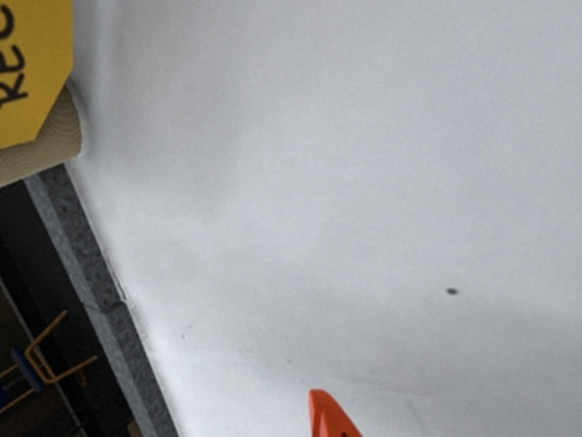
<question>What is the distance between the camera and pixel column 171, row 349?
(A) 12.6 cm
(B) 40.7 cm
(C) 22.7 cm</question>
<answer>(C) 22.7 cm</answer>
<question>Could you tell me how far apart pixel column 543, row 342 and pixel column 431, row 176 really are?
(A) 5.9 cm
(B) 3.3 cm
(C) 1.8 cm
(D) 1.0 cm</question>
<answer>(A) 5.9 cm</answer>
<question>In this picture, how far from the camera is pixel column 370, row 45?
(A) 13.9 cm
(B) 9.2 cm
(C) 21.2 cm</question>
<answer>(B) 9.2 cm</answer>
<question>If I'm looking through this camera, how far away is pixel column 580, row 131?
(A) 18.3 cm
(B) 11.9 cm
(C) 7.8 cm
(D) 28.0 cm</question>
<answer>(C) 7.8 cm</answer>
